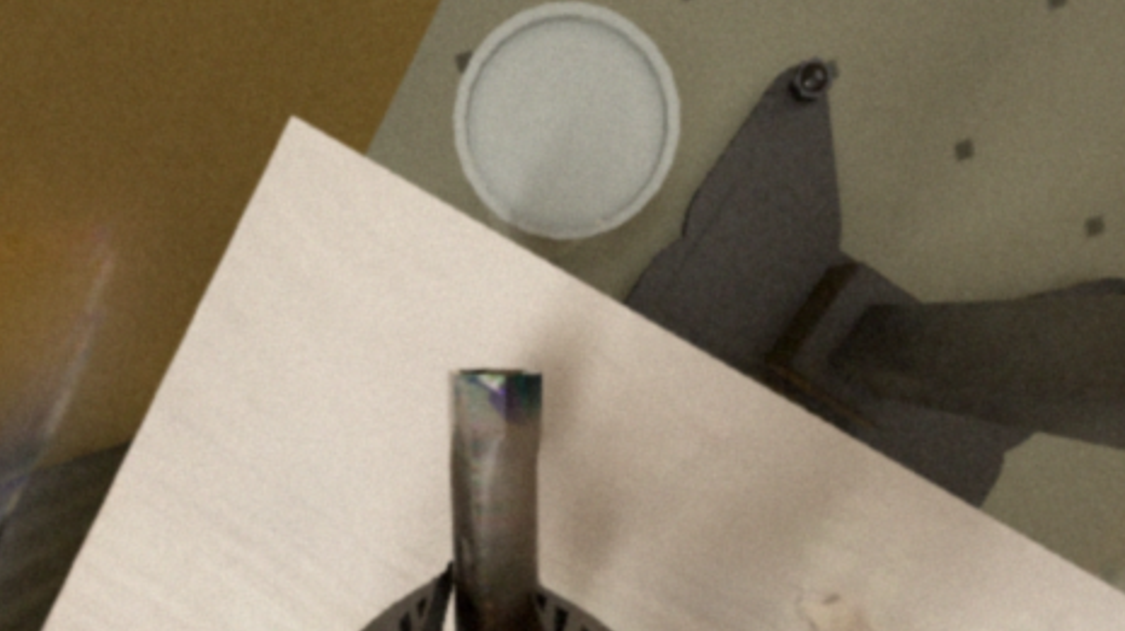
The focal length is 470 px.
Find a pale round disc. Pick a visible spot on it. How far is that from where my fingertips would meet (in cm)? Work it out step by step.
Where the fingertips would meet: at (495, 559), depth ≈ 12.1 cm
Pale round disc: at (606, 119), depth ≈ 49.8 cm
Forward = object depth - fingertip depth = 49.8 - 12.1 = 37.7 cm
Right of the fingertips ≈ 10.7 cm
Down from the fingertips ≈ -31.3 cm
Total distance = sqrt(forward^2 + right^2 + down^2) = sqrt(37.7^2 + 10.7^2 + (-31.3)^2) = 50.2 cm
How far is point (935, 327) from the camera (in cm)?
62.1
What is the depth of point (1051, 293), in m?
0.848
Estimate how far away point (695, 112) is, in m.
0.860
